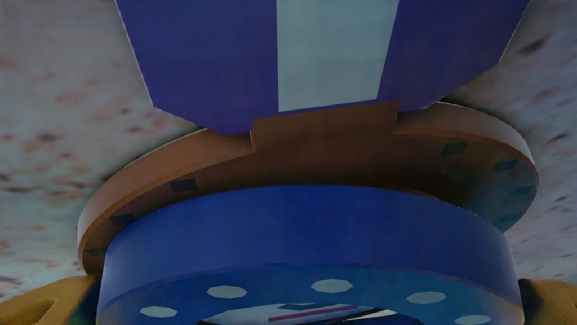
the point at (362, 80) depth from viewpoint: 6.0 cm
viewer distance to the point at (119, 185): 7.7 cm
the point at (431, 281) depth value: 7.0 cm
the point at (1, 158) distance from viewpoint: 7.3 cm
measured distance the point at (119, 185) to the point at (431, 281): 3.9 cm
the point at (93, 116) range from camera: 6.8 cm
